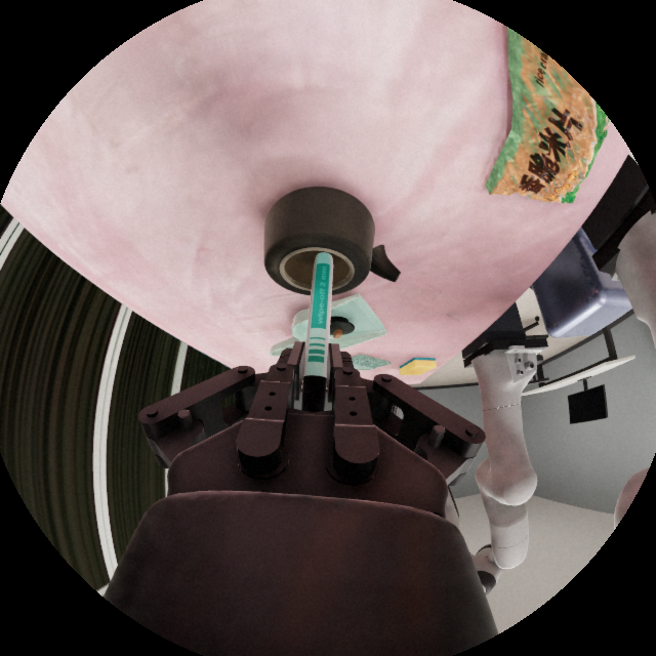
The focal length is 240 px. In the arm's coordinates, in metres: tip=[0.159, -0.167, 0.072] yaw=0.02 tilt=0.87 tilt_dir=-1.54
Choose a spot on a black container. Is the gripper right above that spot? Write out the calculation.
Black container: pixel (298, 218)
Spot straight below the gripper: (323, 222)
Offset right in the picture ≈ -0.016 m
Offset up in the picture ≈ 0.036 m
Picture right, in the arm's axes = (cos(yaw), sin(yaw)) = (cos(0.02), sin(0.02)) = (1.000, 0.020)
Picture up, in the arm's axes = (-sin(yaw), cos(yaw)) = (-0.020, 1.000)
Move = offset right × picture right + offset up × picture up = -0.016 × (1.000, 0.020) + 0.036 × (-0.020, 1.000) = (-0.017, 0.036) m
New position = tip + move = (0.159, -0.167) + (-0.017, 0.036) = (0.142, -0.131) m
Distance to move = √((-0.017)² + 0.036²) = 0.040 m
Lined up (within 0.02 m)? 0.040 ≥ 0.02, so no
